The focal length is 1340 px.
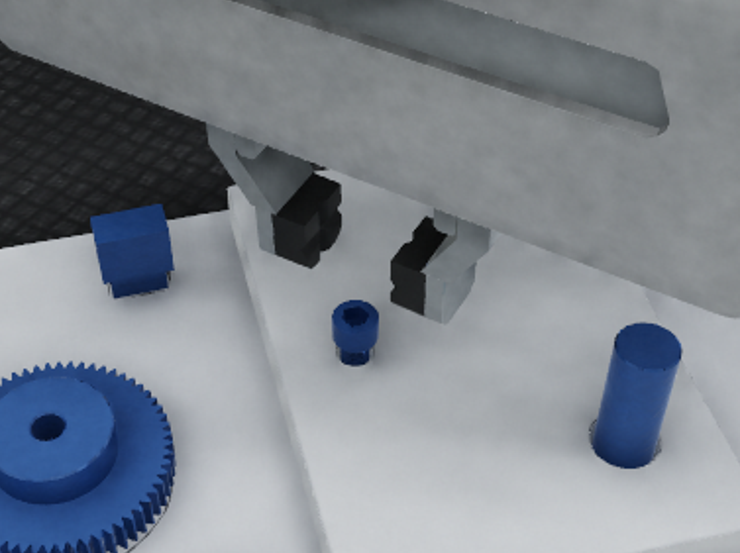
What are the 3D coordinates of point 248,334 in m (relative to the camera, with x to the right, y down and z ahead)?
(-0.035, 0.016, 0.379)

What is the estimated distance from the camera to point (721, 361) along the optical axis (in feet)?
1.230

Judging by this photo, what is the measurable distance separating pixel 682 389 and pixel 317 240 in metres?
0.102

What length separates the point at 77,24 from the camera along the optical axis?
0.304 m

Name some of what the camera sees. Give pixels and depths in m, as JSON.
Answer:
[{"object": "large blue gear", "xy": [63, 448], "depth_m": 0.325}, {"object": "blue block", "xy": [146, 244], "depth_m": 0.374}]

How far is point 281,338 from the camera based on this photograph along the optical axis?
0.360 metres

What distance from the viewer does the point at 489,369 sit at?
1.160 ft

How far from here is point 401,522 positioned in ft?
1.049

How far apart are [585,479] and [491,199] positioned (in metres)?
0.091

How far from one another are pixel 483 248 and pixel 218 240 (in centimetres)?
13.1

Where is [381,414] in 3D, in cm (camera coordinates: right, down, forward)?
(0.3, 3.5, 34.2)

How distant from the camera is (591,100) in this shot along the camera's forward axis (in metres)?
0.248

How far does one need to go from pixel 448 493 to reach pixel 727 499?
6.7 centimetres

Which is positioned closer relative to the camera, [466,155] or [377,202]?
[466,155]

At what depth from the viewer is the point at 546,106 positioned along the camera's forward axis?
0.251 metres

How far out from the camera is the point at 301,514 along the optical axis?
13.27 inches
